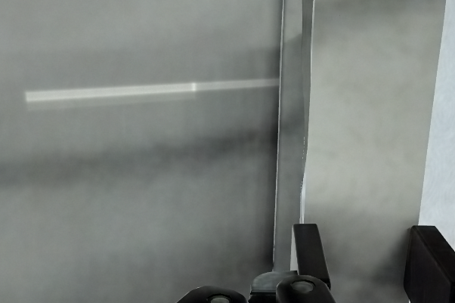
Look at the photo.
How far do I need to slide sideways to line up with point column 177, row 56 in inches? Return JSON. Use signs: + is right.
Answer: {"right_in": -2.5}
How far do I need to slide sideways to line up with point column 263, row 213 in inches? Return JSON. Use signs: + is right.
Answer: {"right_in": -1.1}
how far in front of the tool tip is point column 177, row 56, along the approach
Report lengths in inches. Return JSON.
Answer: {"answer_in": 3.8}
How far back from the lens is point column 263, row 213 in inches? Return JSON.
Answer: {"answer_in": 11.8}
